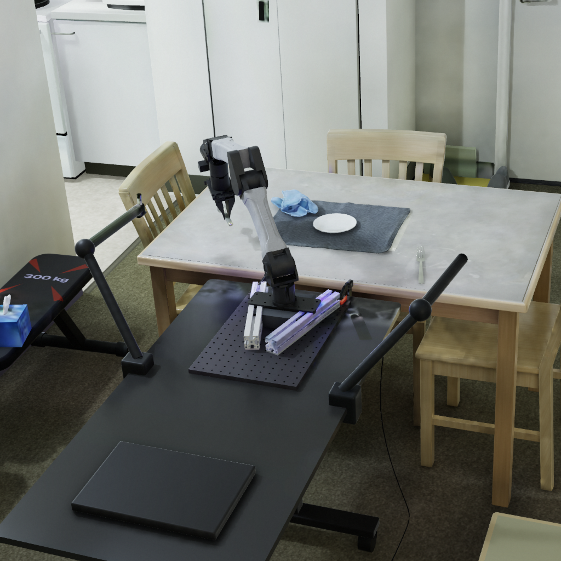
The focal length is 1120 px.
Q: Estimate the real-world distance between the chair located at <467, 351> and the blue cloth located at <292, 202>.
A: approx. 2.5 ft
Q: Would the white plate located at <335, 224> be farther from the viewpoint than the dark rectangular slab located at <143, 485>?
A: yes
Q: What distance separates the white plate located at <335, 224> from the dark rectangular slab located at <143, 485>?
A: approx. 4.4 ft
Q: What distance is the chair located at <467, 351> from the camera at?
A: approx. 11.5 ft
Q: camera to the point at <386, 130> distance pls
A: approx. 13.1 ft
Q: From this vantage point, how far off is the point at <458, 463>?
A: approx. 12.2 ft
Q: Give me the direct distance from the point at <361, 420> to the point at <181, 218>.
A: approx. 3.1 ft
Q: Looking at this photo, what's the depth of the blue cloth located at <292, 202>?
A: approx. 12.2 ft
